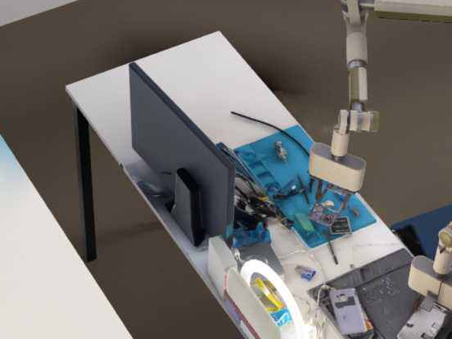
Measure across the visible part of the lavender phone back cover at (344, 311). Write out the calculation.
Physical size: about 7.2 cm
Edge pixels: (334, 315), (360, 307)
Apparent size = sqrt((360 - 334)^2 + (315 - 307)^2) = 27 px
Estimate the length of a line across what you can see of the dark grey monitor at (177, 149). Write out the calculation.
Physical size: about 54.9 cm
Edge pixels: (128, 64), (232, 242)
Apparent size = sqrt((232 - 128)^2 + (242 - 64)^2) = 206 px
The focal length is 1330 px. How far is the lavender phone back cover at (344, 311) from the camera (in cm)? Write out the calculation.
Depth = focal length * physical size / apparent size = 1330 * 7.2 / 27 = 354.7 cm
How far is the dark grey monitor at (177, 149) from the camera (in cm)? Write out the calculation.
Depth = focal length * physical size / apparent size = 1330 * 54.9 / 206 = 354.5 cm
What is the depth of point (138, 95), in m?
3.56
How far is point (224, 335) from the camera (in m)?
4.34
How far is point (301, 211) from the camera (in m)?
3.66
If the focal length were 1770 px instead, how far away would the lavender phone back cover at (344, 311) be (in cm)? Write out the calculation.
Depth = focal length * physical size / apparent size = 1770 * 7.2 / 27 = 472.0 cm
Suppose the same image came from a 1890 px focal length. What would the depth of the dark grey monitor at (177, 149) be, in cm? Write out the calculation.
Depth = focal length * physical size / apparent size = 1890 * 54.9 / 206 = 503.7 cm
